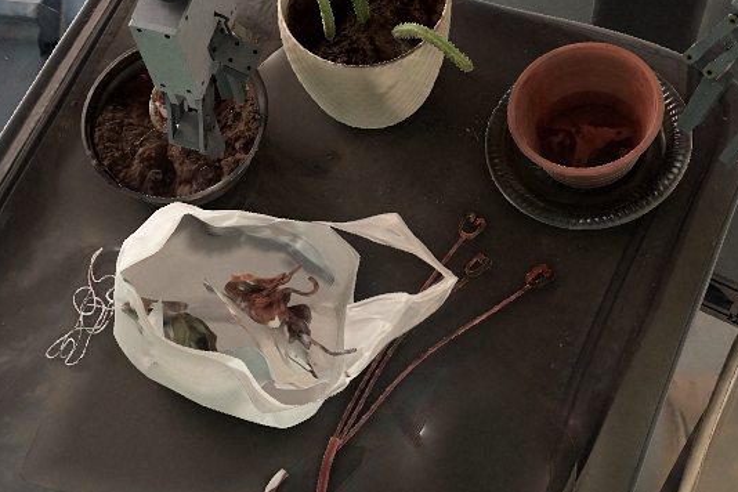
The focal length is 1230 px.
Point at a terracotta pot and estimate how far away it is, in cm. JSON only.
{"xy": [564, 125], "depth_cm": 113.1}
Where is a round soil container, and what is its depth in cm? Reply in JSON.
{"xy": [130, 61], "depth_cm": 118.1}
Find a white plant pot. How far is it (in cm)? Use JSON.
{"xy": [382, 105], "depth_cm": 110.2}
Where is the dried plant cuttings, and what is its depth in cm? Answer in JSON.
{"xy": [270, 296], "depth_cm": 102.8}
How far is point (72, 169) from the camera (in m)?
1.193
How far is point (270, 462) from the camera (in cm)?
105.1
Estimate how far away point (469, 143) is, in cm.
115.9
